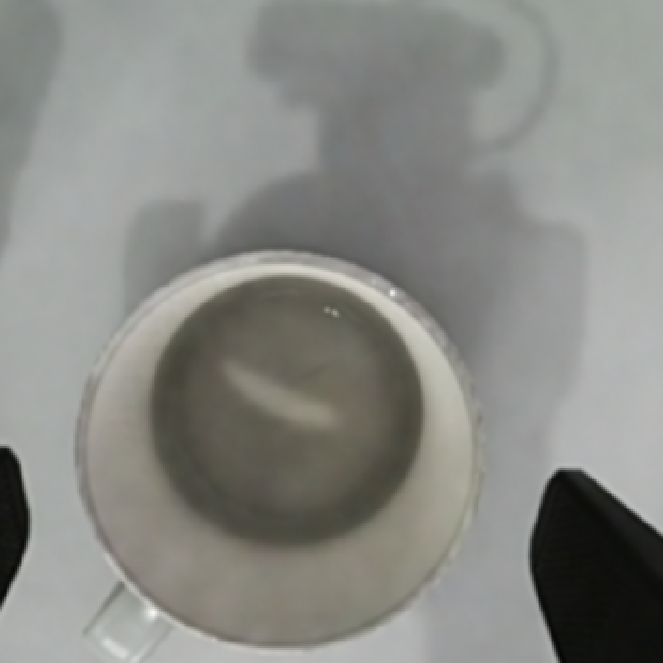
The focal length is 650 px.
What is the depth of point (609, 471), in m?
0.211
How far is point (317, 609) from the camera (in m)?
0.144
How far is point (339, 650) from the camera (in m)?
0.220
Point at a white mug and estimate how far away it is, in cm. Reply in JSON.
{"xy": [279, 486], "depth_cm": 21.0}
